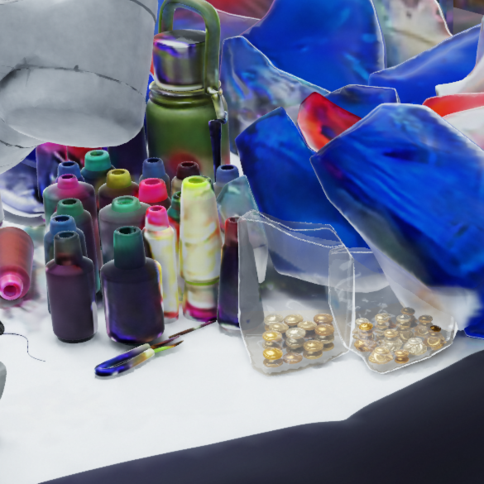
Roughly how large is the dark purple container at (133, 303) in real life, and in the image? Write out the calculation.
Actual span ≈ 11.8 cm
Edges: (128, 225), (134, 345)
Span in the image = √((134 − 128)² + (345 − 225)²) = 120 px
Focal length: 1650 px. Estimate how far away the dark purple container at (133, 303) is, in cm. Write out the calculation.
Distance from the camera = focal length × actual span ÷ span in the image = 1650 × 11.8 ÷ 120 = 162.2 cm
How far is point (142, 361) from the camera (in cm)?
160.5
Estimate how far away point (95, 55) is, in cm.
108.1
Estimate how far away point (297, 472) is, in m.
1.385
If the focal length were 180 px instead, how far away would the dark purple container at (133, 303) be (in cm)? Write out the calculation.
Distance from the camera = focal length × actual span ÷ span in the image = 180 × 11.8 ÷ 120 = 17.7 cm
